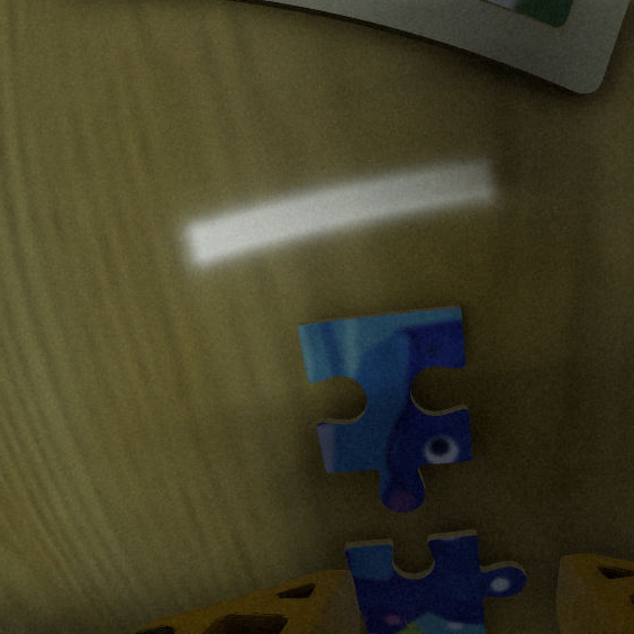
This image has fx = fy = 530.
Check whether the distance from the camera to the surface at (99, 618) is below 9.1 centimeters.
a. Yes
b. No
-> b
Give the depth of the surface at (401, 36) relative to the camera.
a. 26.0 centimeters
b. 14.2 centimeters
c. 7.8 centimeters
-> c
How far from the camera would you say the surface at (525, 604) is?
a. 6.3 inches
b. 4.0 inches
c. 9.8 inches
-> b
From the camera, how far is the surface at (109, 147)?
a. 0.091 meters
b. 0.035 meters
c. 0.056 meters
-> a
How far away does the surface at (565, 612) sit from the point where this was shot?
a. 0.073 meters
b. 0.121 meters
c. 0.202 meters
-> a
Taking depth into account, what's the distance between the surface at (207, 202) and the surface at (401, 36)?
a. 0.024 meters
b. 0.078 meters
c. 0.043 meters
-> c
